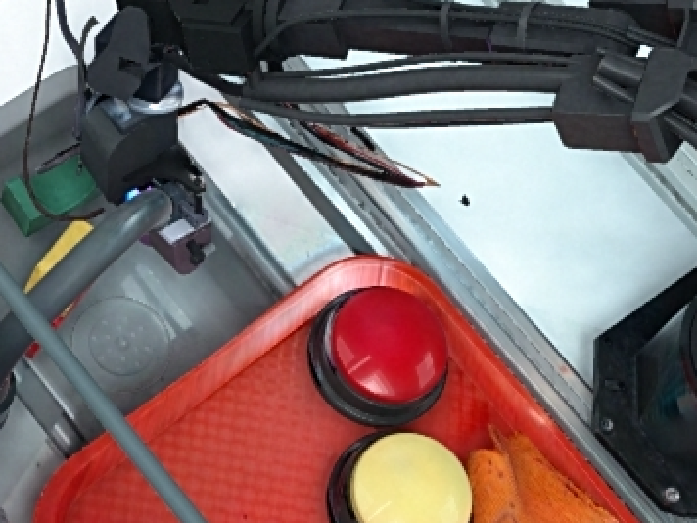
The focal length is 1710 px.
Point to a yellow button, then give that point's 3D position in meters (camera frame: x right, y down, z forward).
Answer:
[384,508], at (0.020, 0.138, 0.967)

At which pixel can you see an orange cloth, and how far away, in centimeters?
[533,504], 102.4 centimeters

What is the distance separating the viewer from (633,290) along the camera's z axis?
1128mm

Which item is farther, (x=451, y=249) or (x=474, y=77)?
(x=451, y=249)

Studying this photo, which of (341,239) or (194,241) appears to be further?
(341,239)

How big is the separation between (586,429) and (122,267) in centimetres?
30.7

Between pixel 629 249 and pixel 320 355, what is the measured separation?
9.64 inches

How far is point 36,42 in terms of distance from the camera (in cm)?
106.3

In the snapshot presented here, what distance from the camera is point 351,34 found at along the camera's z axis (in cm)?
85.6

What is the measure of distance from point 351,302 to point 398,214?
0.078 meters

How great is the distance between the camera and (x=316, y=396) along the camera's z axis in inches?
40.25

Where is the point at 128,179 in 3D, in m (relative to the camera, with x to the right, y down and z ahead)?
(-0.125, -0.047, 0.966)

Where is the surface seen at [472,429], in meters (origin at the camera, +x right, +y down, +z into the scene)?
(0.075, 0.102, 1.045)

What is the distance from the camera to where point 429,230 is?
1.074 m

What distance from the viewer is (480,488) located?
1007mm

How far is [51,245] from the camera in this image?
108.0 centimetres

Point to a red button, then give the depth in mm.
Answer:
[380,365], 999 mm

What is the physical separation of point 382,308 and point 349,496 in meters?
0.113

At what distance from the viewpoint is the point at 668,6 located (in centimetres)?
79.2

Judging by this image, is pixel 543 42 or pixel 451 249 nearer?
pixel 543 42
